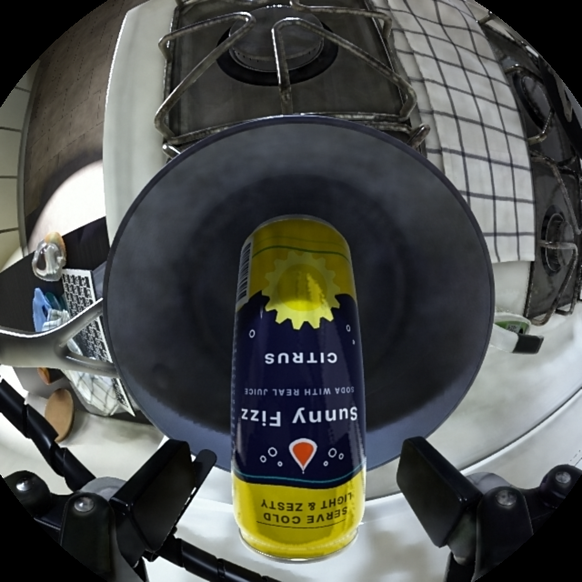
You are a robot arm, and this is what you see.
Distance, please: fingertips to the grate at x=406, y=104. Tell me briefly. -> About 23.6 cm from the grate at x=406, y=104.
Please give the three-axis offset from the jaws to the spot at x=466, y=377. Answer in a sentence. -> It needs 8.1 cm to the right, 2.1 cm up and 1.1 cm forward.
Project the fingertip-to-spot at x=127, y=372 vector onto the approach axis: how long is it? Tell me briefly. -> 1.2 cm ahead.
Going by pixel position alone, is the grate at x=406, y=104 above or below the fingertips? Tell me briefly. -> The grate at x=406, y=104 appears above the fingertips in the frame.
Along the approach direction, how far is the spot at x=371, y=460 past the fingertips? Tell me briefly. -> About 3.1 cm.
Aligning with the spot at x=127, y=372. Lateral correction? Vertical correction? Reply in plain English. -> 7.6 cm to the left and 2.5 cm up, then it's aligned.
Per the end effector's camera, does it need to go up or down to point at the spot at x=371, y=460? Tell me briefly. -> Go down.
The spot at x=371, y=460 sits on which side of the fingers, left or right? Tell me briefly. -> Right, that's it.
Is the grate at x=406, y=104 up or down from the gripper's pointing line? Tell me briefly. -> Shift up.
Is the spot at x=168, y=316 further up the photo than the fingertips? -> Yes.
